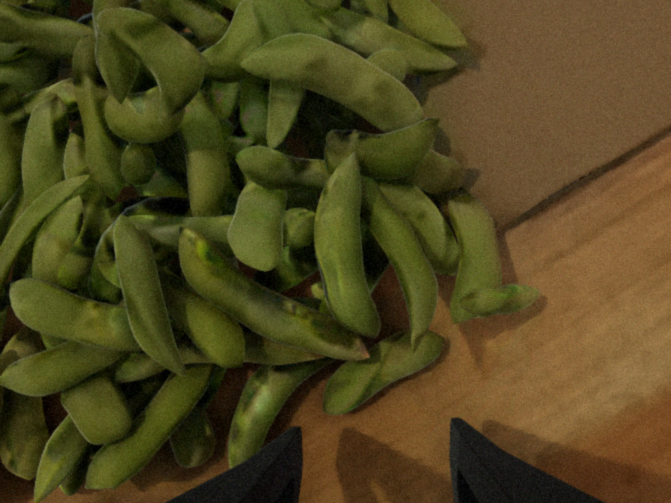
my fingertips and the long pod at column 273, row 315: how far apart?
4.8 centimeters

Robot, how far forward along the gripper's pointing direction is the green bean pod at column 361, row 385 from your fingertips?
1.5 centimeters

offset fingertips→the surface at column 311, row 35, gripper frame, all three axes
left: 1.8 centimeters, up: 11.5 centimeters, forward: 2.0 centimeters

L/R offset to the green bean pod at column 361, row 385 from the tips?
left: 0.5 centimeters

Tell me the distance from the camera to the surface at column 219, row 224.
15.5 centimeters

